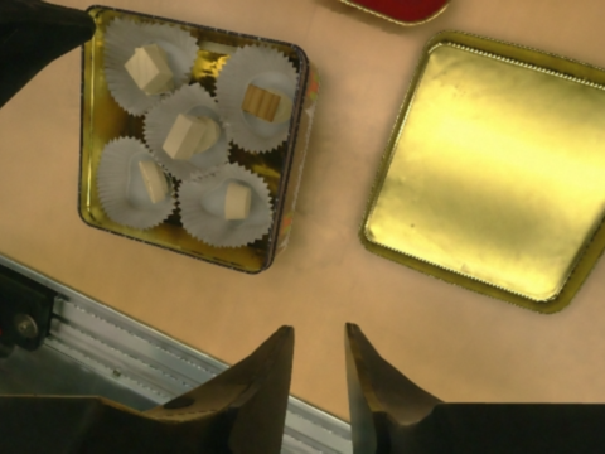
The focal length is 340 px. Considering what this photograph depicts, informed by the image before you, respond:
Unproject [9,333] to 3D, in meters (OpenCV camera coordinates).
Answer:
(-0.328, 0.120, 0.404)

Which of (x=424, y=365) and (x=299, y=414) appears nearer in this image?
(x=424, y=365)

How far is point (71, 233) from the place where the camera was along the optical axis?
1.241ft

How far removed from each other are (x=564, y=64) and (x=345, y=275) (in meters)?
0.227

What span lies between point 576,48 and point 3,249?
0.581 metres

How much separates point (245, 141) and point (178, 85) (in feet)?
0.227

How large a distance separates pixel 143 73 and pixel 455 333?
340 millimetres

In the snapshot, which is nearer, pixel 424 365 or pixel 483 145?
pixel 483 145

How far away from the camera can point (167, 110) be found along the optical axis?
291 mm

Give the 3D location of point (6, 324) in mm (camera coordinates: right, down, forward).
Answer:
(-329, 110, 402)

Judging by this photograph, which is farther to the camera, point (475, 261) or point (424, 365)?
point (424, 365)

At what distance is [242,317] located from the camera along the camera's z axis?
34.9 centimetres

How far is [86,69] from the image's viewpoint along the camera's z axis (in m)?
0.271

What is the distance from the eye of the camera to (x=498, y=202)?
26.2 centimetres

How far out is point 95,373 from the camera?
1.371 ft

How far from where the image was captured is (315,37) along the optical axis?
27.0 cm

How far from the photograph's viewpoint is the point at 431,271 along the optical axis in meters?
0.279
